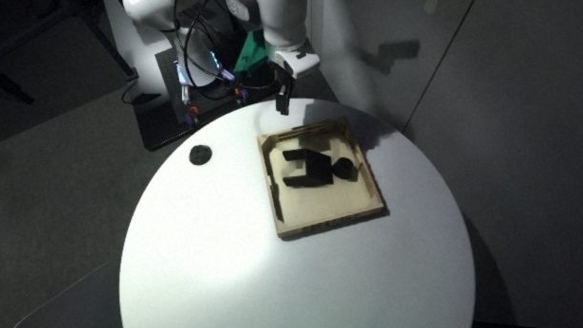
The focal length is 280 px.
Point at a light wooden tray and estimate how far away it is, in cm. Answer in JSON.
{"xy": [343, 206], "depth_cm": 75.8}
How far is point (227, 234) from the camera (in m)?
0.746
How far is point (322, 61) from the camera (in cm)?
231.1
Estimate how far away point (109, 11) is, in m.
1.528
